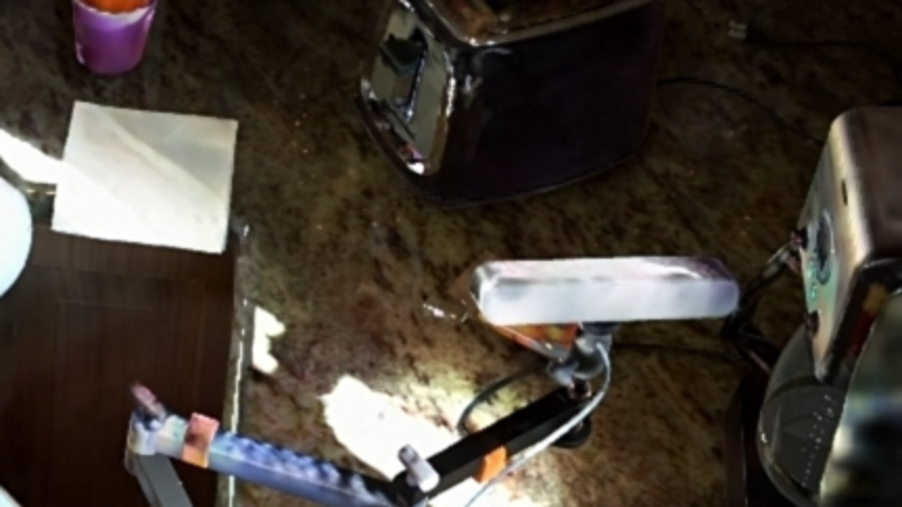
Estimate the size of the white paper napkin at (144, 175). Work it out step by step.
Actual size ~ 15.4 cm
Edge pixels: (60, 165), (231, 187)
Size in the image = sqrt((231 - 60)**2 + (187 - 165)**2) = 172 px
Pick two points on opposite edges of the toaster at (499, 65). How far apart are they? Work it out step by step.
Actual size ~ 28.7 cm
Edge pixels: (355, 102), (663, 25)
Size in the image = sqrt((663 - 355)**2 + (102 - 25)**2) = 317 px
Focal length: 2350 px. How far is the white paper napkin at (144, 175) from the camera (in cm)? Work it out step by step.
Depth = focal length * actual size / size in the image = 2350 * 15.4 / 172 = 210.4 cm
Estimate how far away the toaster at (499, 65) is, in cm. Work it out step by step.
Depth = focal length * actual size / size in the image = 2350 * 28.7 / 317 = 212.8 cm
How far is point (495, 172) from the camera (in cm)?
206.4
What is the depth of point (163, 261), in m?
2.140
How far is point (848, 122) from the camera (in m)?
1.702
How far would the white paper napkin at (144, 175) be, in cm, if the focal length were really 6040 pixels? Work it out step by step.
Depth = focal length * actual size / size in the image = 6040 * 15.4 / 172 = 540.8 cm
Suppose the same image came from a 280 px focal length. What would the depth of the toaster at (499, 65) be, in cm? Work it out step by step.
Depth = focal length * actual size / size in the image = 280 * 28.7 / 317 = 25.4 cm
